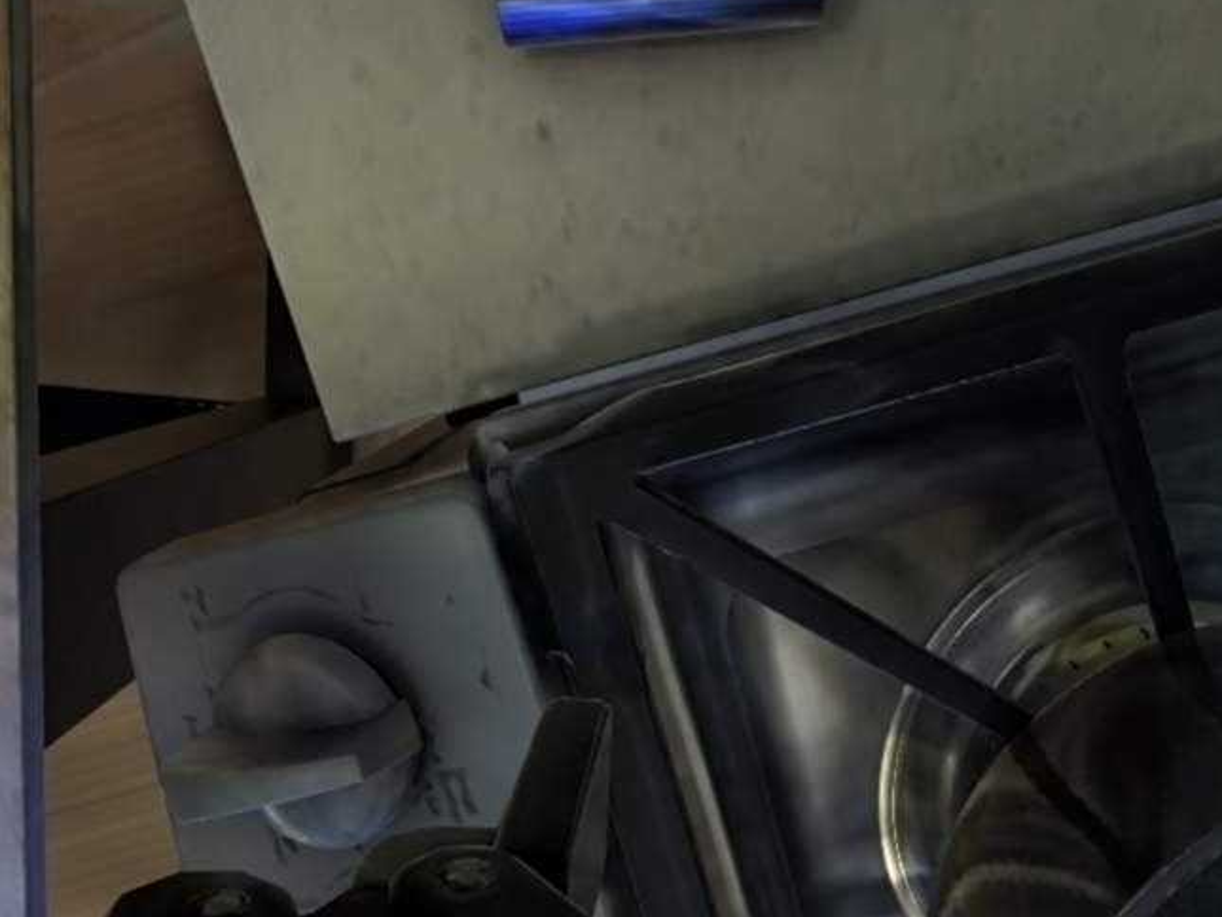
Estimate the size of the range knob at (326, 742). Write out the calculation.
Physical span ~ 5.0 cm
Opposite edges: (212, 723), (414, 758)
Span in pixels = sqrt((414 - 212)**2 + (758 - 723)**2) = 205 px
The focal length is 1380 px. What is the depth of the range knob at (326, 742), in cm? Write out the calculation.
Distance = focal length * physical span / span in pixels = 1380 * 5.0 / 205 = 33.7 cm
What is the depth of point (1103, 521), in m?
0.38
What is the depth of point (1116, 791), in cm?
25.2
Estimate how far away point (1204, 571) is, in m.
0.37
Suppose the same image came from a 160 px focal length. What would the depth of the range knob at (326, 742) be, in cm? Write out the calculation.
Distance = focal length * physical span / span in pixels = 160 * 5.0 / 205 = 3.9 cm
